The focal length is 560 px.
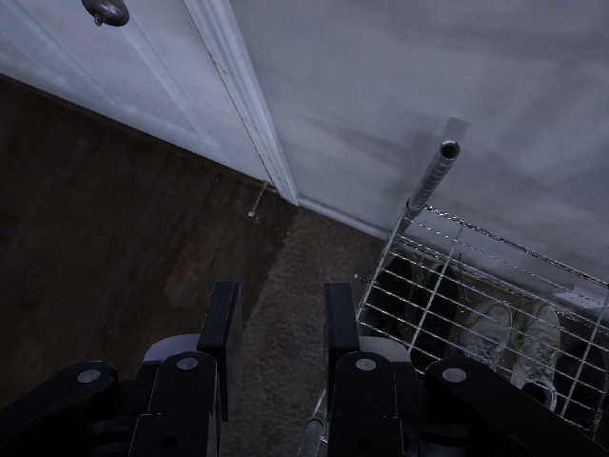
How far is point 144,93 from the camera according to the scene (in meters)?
1.11

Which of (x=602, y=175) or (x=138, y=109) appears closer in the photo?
(x=602, y=175)

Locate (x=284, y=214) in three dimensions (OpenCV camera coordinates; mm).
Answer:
(-53, -37, 1510)

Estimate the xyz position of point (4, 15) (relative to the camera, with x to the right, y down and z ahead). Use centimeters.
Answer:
(-53.2, -37.7, 99.2)

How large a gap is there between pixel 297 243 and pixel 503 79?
3.373ft

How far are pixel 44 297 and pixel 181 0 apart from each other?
1.15 m

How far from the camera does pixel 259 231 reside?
1.51 meters

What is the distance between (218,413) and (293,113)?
72.7 cm

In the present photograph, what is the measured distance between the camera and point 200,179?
1.54 metres

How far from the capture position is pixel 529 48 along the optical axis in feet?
1.42

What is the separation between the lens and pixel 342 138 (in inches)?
32.87

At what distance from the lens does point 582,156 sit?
0.57 metres

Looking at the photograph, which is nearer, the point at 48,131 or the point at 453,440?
the point at 453,440

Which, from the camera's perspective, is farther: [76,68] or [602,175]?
[76,68]

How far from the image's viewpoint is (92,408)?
4.22 inches

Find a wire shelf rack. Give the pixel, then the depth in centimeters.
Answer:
(438, 162), 62.0 centimeters

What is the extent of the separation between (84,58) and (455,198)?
72.2 centimetres

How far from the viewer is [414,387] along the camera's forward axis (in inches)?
4.67
